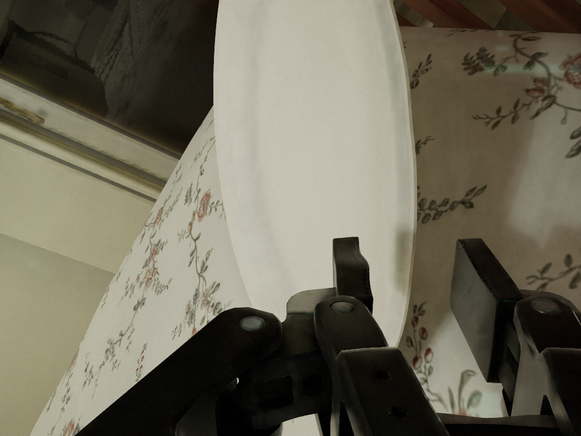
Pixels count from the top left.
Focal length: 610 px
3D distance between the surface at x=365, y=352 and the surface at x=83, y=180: 0.73 m
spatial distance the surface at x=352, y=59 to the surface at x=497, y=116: 0.08 m
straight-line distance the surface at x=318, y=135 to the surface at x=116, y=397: 0.35 m
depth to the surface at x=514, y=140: 0.26 m
